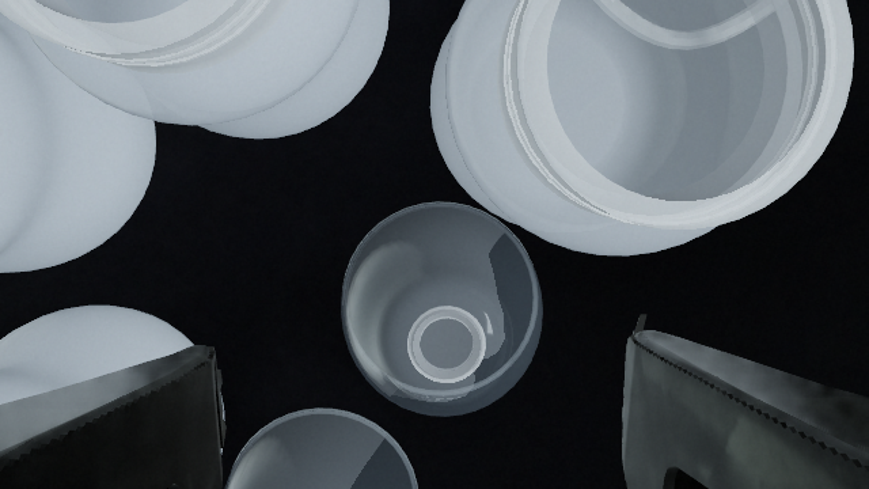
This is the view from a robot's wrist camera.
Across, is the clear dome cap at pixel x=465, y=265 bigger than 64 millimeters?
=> No.
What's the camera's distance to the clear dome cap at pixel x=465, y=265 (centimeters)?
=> 15.8 centimeters.
